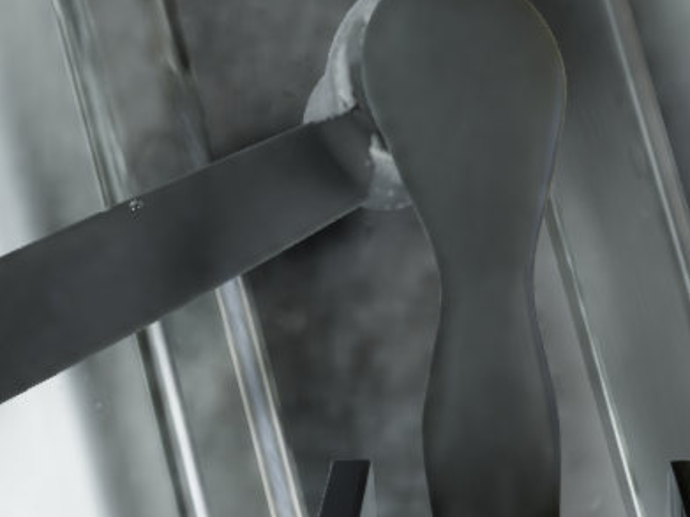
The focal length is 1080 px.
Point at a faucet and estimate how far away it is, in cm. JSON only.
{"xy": [11, 323], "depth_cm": 20.2}
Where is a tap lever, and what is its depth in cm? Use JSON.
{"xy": [470, 193], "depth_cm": 19.2}
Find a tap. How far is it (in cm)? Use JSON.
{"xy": [337, 115], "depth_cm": 22.0}
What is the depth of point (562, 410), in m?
0.306
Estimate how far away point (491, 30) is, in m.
0.205
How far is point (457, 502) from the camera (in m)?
0.174
